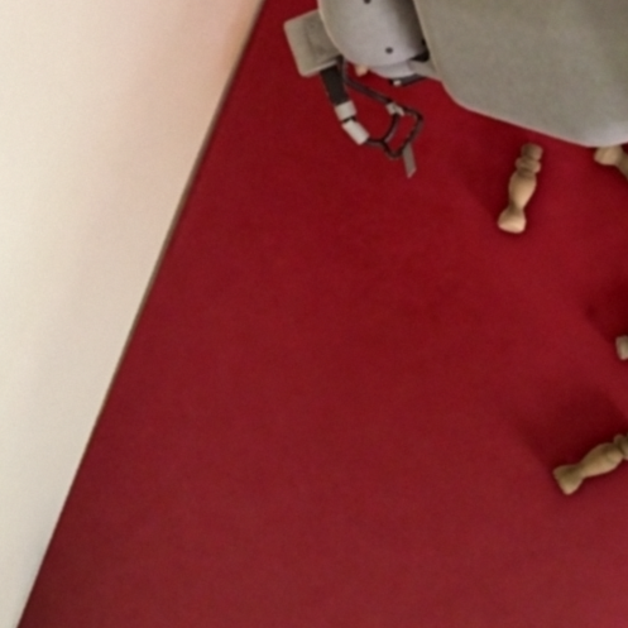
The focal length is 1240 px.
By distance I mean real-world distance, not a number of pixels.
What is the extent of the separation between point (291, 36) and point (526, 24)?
0.912ft

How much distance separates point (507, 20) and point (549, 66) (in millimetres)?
34

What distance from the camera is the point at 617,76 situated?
2.086 ft

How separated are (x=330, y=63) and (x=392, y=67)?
0.278 feet

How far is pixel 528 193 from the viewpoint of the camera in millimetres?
1089

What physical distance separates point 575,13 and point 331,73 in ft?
0.968

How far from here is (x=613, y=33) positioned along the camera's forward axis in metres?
0.632

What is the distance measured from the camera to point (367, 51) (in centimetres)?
81.3

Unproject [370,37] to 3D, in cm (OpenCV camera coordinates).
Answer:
(3.6, -17.7, 80.3)

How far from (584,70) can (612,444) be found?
456 mm

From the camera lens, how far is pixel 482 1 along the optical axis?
0.687 meters

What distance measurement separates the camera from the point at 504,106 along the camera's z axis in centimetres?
73.0

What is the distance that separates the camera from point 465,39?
719 millimetres

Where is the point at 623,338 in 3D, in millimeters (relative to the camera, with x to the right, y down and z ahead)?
(256, 20, 1045)

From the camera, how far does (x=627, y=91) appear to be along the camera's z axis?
63.5 centimetres

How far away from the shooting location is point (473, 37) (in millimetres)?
711

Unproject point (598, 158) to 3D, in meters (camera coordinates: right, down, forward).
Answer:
(0.243, -0.133, 1.083)
